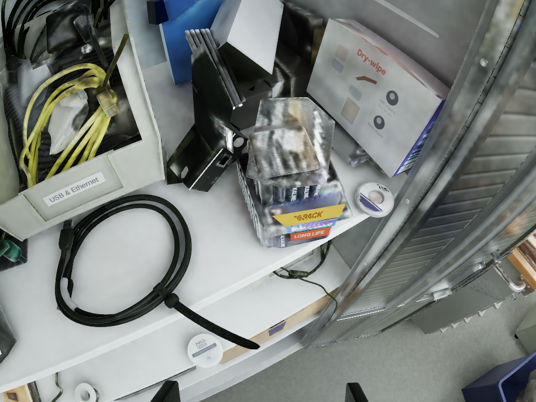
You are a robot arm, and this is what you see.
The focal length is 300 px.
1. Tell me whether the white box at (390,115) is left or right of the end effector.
right
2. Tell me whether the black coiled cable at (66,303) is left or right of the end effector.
left
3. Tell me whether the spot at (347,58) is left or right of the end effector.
right
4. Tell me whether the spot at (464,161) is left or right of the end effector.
right
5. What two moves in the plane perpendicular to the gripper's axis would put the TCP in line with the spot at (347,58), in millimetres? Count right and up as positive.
(80, 260)
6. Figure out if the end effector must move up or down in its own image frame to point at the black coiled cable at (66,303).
up
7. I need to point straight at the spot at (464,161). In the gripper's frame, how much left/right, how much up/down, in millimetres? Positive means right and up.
(168, 143)
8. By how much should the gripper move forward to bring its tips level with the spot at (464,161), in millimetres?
67
